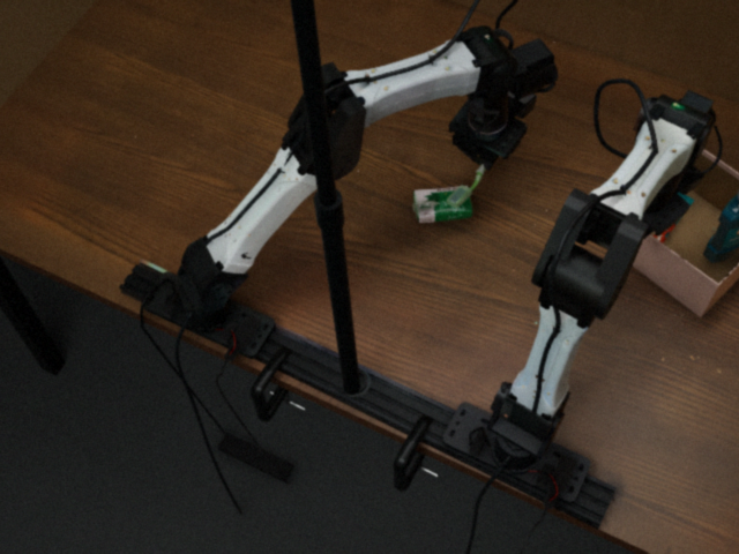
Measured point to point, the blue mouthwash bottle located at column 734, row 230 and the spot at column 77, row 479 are 4.8 ft apart.
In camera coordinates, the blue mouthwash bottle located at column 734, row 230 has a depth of 5.2 ft.
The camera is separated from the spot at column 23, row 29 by 6.0 ft.
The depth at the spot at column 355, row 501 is 7.4 ft.
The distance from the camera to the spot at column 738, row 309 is 5.3 ft.
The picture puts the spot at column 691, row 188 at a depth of 4.8 ft.
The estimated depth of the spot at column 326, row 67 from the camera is 4.5 ft.
